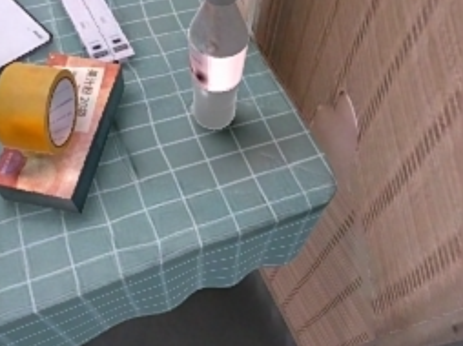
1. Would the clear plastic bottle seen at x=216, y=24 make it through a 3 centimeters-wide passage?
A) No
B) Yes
A)
